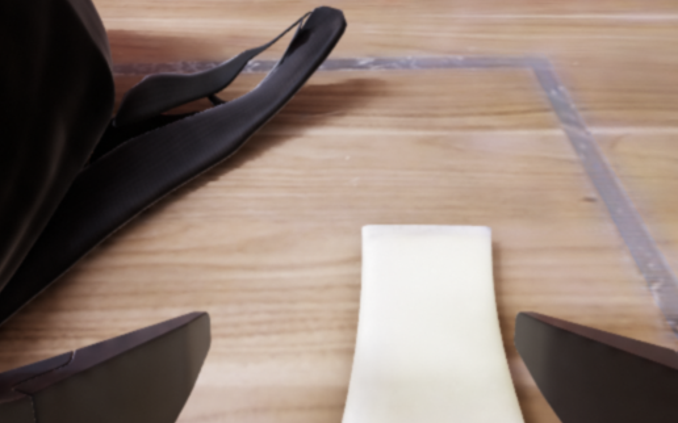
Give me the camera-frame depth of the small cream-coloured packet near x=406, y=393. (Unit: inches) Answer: 5.6
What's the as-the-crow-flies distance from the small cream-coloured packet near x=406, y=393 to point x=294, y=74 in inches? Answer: 8.0
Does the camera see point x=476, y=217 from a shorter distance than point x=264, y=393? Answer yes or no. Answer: No.
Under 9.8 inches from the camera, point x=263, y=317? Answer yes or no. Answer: Yes.
